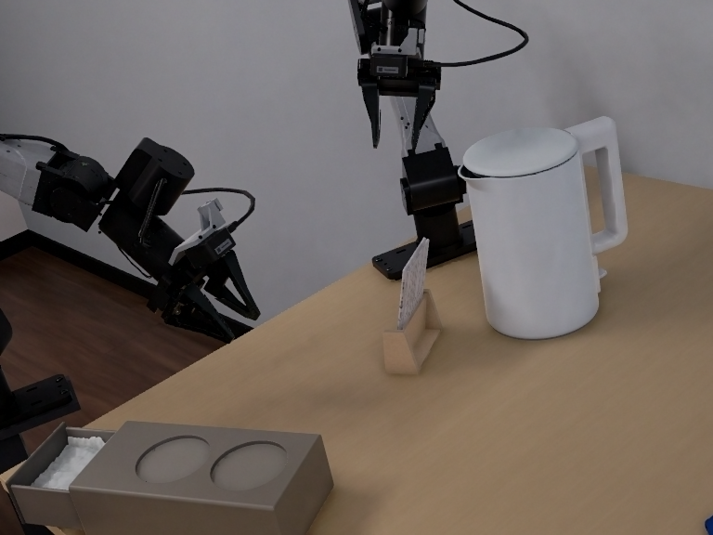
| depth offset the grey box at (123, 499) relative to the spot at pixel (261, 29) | -1.2 m |
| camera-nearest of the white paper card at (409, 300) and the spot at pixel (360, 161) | the white paper card at (409, 300) |
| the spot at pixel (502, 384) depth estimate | 1.3 m |
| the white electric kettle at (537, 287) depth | 1.3 m |
